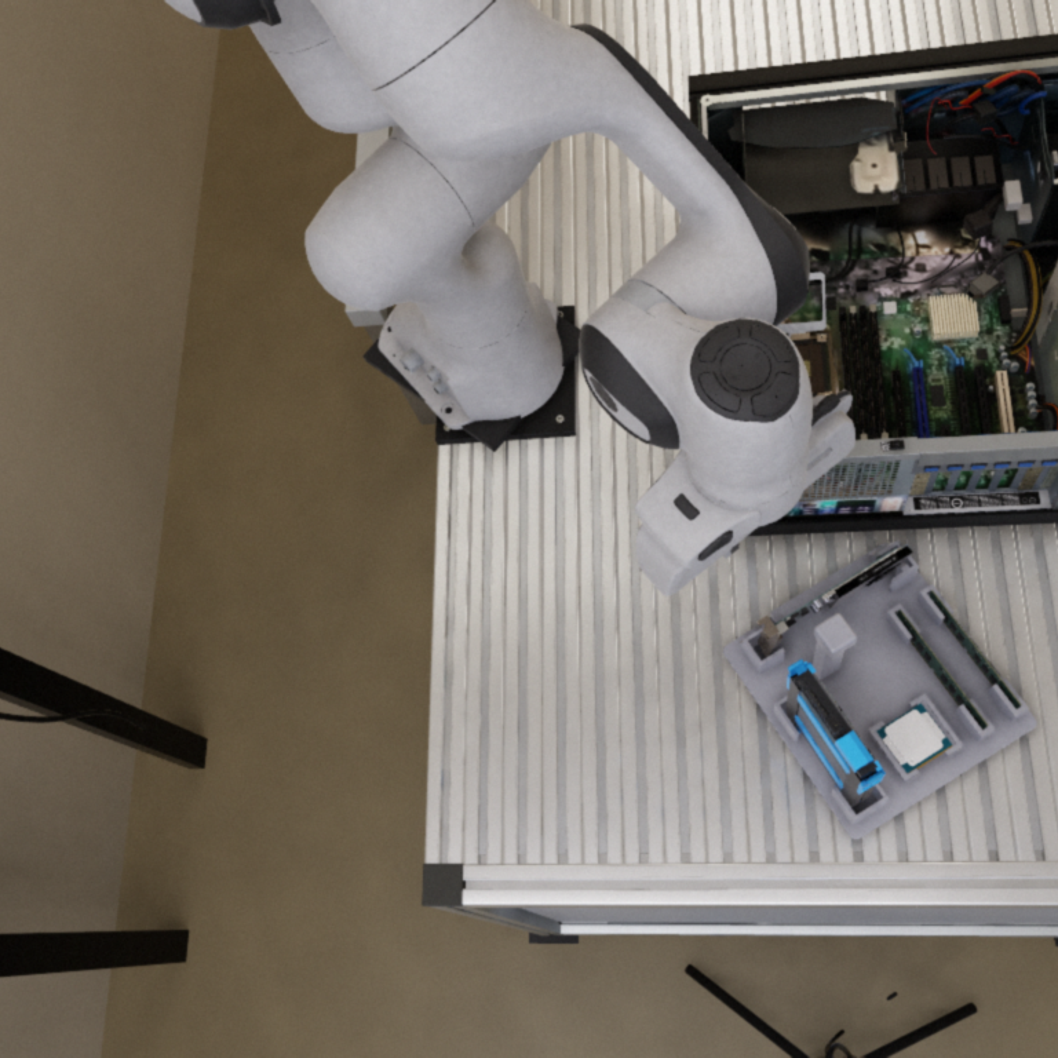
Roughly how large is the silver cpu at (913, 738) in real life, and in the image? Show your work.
Physical size ≈ 5.0 cm
Opposite edges: (892, 753), (936, 724)
Size in pixels = √((936 - 892)² + (753 - 724)²) = 53 px
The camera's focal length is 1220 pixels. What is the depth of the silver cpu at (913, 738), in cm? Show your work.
Distance = focal length × physical size / size in pixels = 1220 × 5.0 / 53 = 115.1 cm
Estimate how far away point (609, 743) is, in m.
1.227
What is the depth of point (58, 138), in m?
2.070
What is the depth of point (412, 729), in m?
2.126
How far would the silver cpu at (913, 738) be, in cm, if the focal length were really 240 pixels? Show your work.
Distance = focal length × physical size / size in pixels = 240 × 5.0 / 53 = 22.6 cm
